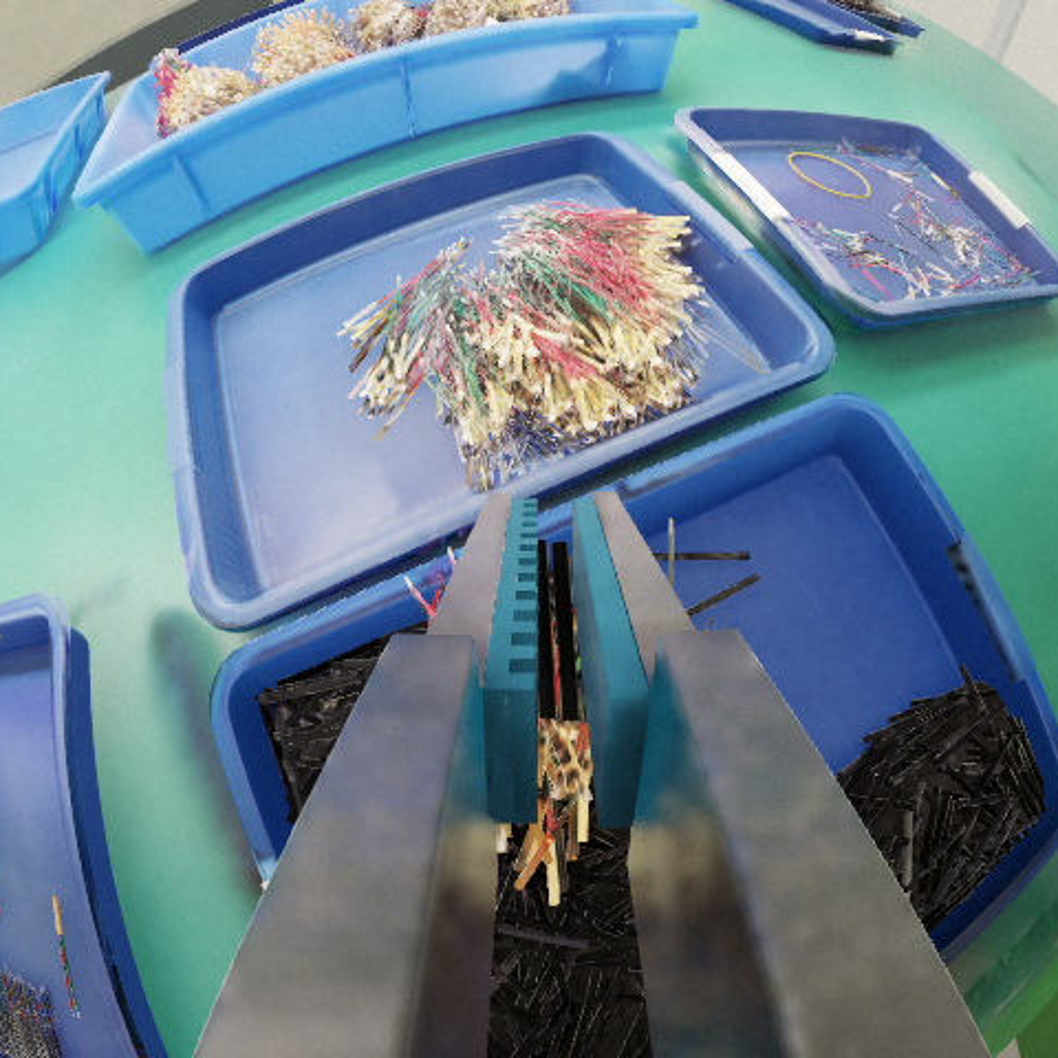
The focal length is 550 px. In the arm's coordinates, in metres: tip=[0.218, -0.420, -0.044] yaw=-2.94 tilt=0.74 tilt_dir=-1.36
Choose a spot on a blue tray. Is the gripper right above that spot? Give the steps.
Blue tray: pixel (29, 693)
Where the gripper would land: (552, 559)
Offset right in the picture: about -0.202 m
Offset up in the picture: about -0.034 m
Picture right, in the arm's axes = (cos(yaw), sin(yaw)) = (cos(-2.94), sin(-2.94)) = (-0.980, -0.200)
Picture up, in the arm's axes = (-sin(yaw), cos(yaw)) = (0.200, -0.980)
Move = offset right * picture right + offset up * picture up = -0.202 * (-0.980, -0.200) + (-0.034) * (0.200, -0.980) = (0.191, 0.074) m
Goal = tip + move = (0.218, -0.420) + (0.191, 0.074) = (0.409, -0.346) m
Length of the move = sqrt(0.191^2 + 0.074^2) = 0.205 m
Lined up (within 0.02 m)? 0.205 >= 0.02, so no
